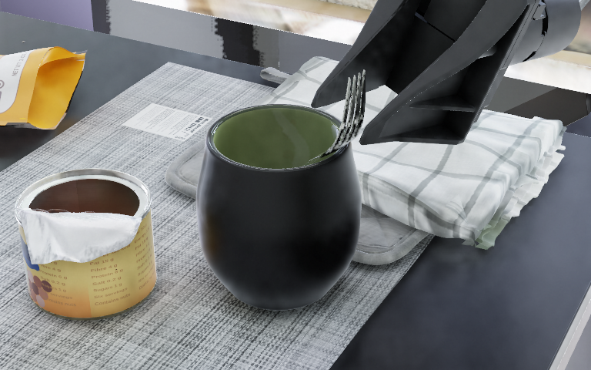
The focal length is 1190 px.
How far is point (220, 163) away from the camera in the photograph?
705mm

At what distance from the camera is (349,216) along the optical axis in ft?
2.38

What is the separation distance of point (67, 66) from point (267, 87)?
172 millimetres

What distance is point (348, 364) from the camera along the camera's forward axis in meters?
0.71

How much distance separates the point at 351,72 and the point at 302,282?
0.433 feet

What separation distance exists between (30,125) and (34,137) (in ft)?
0.08

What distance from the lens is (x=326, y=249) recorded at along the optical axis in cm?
71.9

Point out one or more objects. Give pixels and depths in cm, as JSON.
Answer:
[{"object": "can", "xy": [119, 201], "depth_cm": 79.5}, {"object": "fork", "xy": [357, 120], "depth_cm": 68.0}, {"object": "black mug", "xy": [272, 210], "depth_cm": 69.9}, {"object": "orange snack pouch", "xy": [53, 72], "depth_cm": 100.7}]

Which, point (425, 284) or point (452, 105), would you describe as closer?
point (452, 105)

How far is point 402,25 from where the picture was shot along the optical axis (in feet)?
2.33

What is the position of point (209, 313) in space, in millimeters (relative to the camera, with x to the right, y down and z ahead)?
(-55, 81, 754)

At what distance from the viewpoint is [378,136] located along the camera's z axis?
2.207ft

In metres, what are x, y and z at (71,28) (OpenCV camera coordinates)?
(-0.217, -0.152, 1.154)

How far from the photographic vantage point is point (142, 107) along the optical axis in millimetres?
1002

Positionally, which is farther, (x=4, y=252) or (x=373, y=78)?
(x=4, y=252)

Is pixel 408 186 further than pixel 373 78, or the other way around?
pixel 408 186

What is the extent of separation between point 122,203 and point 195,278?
7.1 centimetres

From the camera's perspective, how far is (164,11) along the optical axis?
4.336 ft
